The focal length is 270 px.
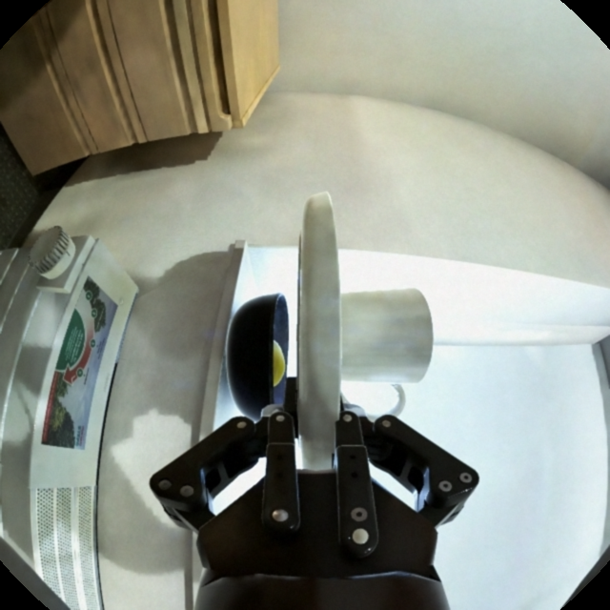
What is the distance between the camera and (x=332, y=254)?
0.438ft

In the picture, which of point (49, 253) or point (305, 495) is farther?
point (49, 253)

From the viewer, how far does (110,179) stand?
53.3 centimetres

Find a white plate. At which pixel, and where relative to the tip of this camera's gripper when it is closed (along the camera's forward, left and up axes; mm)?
[321, 250], offset (-34, -4, 81)

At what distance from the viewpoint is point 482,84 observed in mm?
645

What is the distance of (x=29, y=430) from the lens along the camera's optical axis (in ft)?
0.503

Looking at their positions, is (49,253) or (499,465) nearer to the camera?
(49,253)

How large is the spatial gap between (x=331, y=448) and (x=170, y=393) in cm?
26.3

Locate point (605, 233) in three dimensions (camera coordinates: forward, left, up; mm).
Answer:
(543, -1112, 262)

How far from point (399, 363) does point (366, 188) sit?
0.407 meters

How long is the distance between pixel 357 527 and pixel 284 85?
3.738 feet

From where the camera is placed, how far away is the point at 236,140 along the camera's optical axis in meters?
0.592

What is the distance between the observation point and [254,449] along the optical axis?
0.384ft

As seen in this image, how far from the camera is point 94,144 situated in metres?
0.403

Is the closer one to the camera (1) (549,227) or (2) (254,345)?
(2) (254,345)

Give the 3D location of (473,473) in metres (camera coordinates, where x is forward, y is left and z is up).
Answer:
(0.080, -0.067, -0.067)

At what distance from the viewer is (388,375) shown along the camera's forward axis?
0.702 feet

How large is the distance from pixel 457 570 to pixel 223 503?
70.3cm

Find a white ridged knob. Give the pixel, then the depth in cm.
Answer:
[41, 254], 20.1 cm
